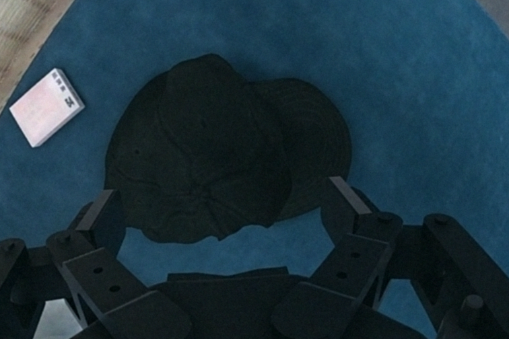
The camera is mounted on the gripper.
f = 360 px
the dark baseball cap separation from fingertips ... 92 mm
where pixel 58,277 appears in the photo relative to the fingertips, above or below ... below
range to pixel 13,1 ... 406 mm
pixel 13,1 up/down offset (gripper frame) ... up: 139 mm
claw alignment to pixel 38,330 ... left: 198 mm; down: 221 mm
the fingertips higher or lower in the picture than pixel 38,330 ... higher
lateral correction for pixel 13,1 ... left
